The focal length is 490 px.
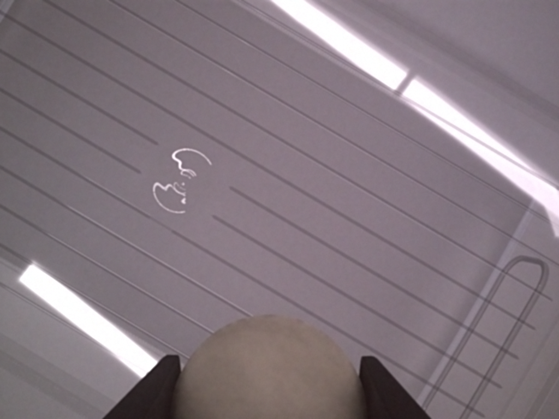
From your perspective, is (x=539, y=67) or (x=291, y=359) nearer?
(x=291, y=359)

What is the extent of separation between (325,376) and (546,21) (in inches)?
8.43

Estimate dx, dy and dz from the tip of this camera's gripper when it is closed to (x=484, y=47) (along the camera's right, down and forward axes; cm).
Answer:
(9.7, -11.1, 11.9)

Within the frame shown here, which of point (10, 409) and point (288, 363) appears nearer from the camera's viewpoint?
point (288, 363)

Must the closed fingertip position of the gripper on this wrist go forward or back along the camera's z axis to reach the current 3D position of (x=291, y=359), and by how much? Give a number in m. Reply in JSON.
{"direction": "back", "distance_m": 0.018}

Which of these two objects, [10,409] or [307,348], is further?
[10,409]

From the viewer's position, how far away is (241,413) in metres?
0.082

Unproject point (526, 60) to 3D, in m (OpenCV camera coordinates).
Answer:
(0.114, -0.069, 0.225)

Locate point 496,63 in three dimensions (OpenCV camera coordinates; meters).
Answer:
(0.100, -0.067, 0.225)

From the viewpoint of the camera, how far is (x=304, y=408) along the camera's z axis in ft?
0.273

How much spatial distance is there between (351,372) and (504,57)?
0.618ft

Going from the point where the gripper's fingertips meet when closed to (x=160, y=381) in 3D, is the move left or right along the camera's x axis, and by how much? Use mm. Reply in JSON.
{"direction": "left", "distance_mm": 20}

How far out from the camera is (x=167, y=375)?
0.303 feet

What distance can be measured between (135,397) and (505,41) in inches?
8.71

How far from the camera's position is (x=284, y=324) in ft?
0.316

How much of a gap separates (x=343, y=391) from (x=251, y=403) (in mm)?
17

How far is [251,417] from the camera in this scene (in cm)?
8.2

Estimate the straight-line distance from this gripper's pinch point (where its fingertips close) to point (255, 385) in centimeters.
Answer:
2.3

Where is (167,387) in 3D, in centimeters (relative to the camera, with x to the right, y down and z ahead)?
(-2.1, 3.4, 9.2)

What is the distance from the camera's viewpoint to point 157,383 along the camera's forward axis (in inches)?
3.49

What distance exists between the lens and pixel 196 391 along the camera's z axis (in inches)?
3.47

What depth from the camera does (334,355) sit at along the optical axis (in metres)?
0.094

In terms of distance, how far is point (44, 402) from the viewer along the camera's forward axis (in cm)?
22.3
